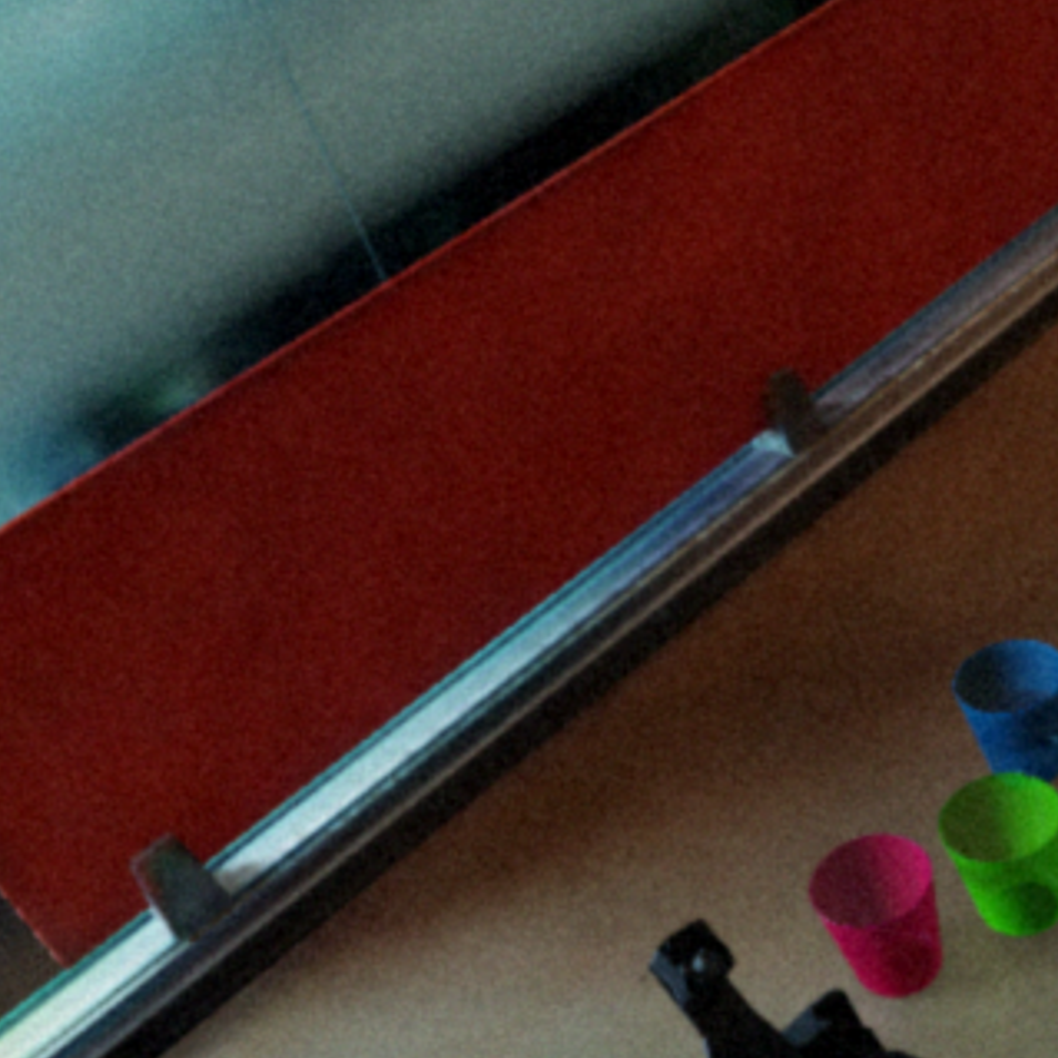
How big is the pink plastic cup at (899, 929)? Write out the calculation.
Actual size ≈ 9.9 cm
Opposite edges: (846, 842), (931, 979)
Apparent size = sqrt((931 - 846)^2 + (979 - 842)^2) = 161 px
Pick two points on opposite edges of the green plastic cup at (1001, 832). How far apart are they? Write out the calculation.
Actual size ≈ 10.2 cm
Opposite edges: (998, 773), (1008, 934)
Apparent size = sqrt((1008 - 998)^2 + (934 - 773)^2) = 161 px
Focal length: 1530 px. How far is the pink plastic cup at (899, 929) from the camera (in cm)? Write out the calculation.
Depth = focal length * actual size / apparent size = 1530 * 9.9 / 161 = 94.1 cm
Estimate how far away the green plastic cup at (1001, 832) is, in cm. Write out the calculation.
Depth = focal length * actual size / apparent size = 1530 * 10.2 / 161 = 96.9 cm
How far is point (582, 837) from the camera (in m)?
1.189
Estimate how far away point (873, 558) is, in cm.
134.9
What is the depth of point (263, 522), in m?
1.140
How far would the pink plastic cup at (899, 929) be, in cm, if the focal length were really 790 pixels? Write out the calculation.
Depth = focal length * actual size / apparent size = 790 * 9.9 / 161 = 48.6 cm
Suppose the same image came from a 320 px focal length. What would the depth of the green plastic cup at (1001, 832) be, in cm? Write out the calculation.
Depth = focal length * actual size / apparent size = 320 * 10.2 / 161 = 20.3 cm
